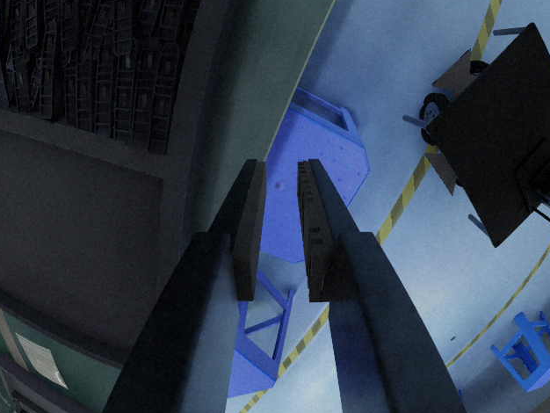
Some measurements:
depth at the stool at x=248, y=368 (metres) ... 0.761
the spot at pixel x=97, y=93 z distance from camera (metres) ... 0.131
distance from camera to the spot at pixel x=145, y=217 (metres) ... 0.185
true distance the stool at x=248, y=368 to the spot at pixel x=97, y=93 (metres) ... 0.833
